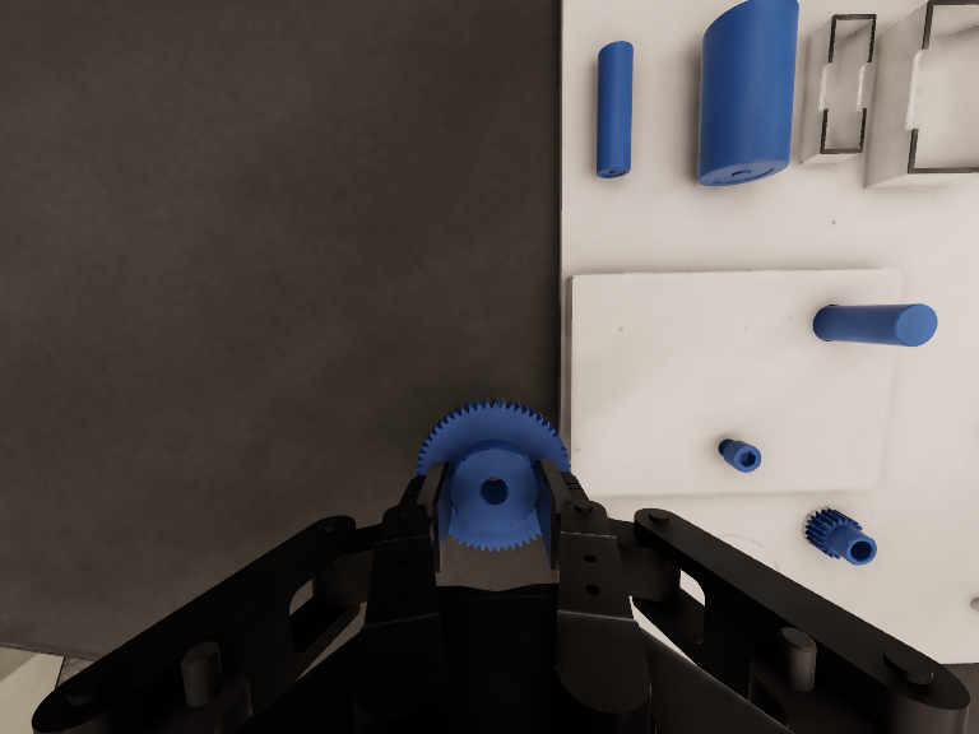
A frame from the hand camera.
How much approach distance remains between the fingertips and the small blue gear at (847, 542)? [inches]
1.4 inches
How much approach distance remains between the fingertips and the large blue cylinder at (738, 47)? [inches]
0.9 inches
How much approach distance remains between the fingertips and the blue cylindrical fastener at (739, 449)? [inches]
1.0 inches
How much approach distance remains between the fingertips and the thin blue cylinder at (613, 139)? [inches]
1.5 inches
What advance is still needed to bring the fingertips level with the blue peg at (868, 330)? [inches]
0.6 inches
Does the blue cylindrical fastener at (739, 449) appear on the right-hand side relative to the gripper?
yes
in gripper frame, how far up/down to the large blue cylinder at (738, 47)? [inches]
6.6 inches up
